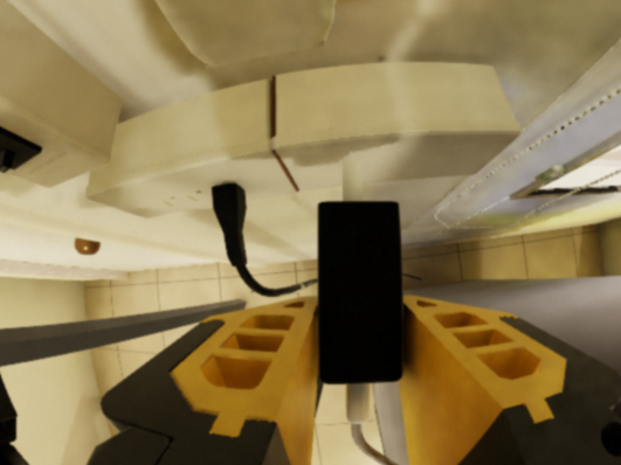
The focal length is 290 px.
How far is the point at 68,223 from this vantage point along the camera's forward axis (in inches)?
12.23

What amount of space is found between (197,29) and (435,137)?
0.350ft

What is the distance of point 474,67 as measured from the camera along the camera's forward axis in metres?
0.12

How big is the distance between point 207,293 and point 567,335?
4.821ft

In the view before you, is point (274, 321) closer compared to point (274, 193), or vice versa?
point (274, 321)

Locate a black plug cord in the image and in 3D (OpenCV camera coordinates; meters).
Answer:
[222,198], at (-0.048, -0.019, 0.155)

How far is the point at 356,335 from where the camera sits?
69 millimetres

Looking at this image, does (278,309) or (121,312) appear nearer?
(278,309)

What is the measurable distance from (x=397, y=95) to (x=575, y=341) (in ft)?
0.83

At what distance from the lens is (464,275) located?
1267mm

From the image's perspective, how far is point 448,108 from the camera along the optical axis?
0.388 ft

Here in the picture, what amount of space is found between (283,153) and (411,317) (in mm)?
92

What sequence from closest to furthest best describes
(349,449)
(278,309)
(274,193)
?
(278,309) < (274,193) < (349,449)

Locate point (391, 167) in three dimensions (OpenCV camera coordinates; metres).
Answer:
(0.045, -0.037, 0.157)

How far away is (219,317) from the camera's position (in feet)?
0.22

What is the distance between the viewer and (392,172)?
165mm

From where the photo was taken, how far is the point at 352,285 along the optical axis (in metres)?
0.07

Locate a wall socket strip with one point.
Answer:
(454, 116)

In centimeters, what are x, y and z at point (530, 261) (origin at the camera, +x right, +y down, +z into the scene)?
(115.6, 14.6, 122.4)

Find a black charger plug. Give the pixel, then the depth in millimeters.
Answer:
[364,235], 74 millimeters
